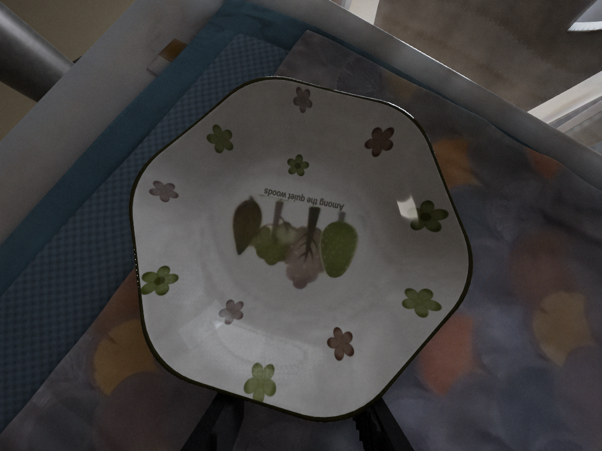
Is the spot at pixel (x=30, y=122) farther from the camera than the spot at pixel (x=223, y=280)?
=> yes
What's the camera depth reading for the spot at pixel (x=583, y=40)?
=> 0.201 meters
Could you work out the distance between the spot at pixel (x=30, y=148) and the spot at pixel (x=223, y=280)?
=> 0.230 meters
Which one's nearer, the spot at pixel (x=30, y=148) or the spot at pixel (x=7, y=364)?
=> the spot at pixel (x=7, y=364)
I want to know how far the spot at pixel (x=428, y=145) is from the camera.
=> 0.127 meters
Depth reading at the spot at pixel (x=150, y=254)?
=> 0.122 meters
